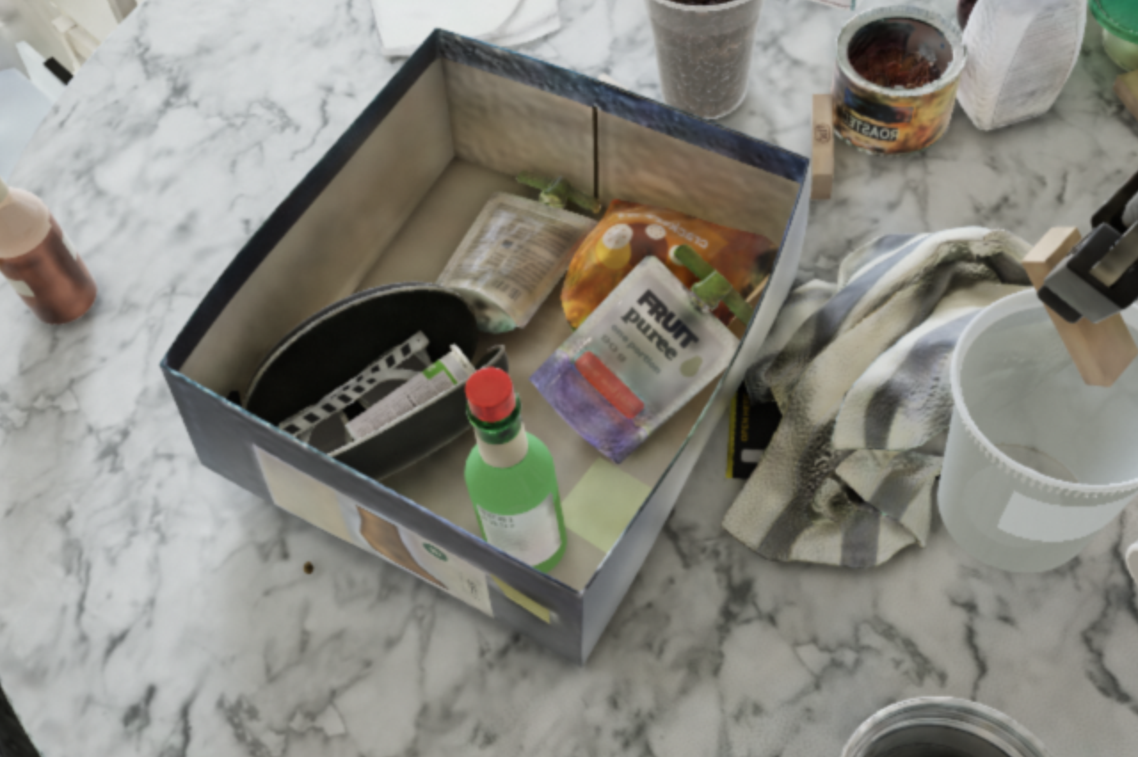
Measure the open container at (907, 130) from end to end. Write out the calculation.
Actual size: about 10.5 cm
Opposite edges: (889, 155), (906, 5)
Size in the image = sqrt((906 - 889)^2 + (155 - 5)^2) = 151 px
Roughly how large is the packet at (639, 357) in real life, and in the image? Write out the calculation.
Actual size: about 10.7 cm
Opposite edges: (571, 426), (699, 298)
Size in the image = sqrt((699 - 571)^2 + (426 - 298)^2) = 181 px
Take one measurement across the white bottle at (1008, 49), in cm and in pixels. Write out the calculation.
Actual size: about 7.2 cm
Opposite edges: (967, 45), (1077, 56)
Size in the image = sqrt((1077 - 967)^2 + (56 - 45)^2) = 111 px
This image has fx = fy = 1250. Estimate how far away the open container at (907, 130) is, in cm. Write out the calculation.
Depth = focal length * actual size / size in the image = 1250 * 10.5 / 151 = 86.9 cm
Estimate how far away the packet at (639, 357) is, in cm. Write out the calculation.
Depth = focal length * actual size / size in the image = 1250 * 10.7 / 181 = 73.9 cm
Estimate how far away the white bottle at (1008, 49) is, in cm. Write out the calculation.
Depth = focal length * actual size / size in the image = 1250 * 7.2 / 111 = 81.1 cm
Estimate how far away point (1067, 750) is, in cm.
64.9
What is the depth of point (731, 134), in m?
0.755
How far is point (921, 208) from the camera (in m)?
0.850
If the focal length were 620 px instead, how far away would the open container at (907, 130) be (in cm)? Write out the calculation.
Depth = focal length * actual size / size in the image = 620 * 10.5 / 151 = 43.1 cm
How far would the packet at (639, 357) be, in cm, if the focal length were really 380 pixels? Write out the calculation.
Depth = focal length * actual size / size in the image = 380 * 10.7 / 181 = 22.5 cm
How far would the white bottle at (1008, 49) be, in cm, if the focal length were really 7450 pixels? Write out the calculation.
Depth = focal length * actual size / size in the image = 7450 * 7.2 / 111 = 483.2 cm
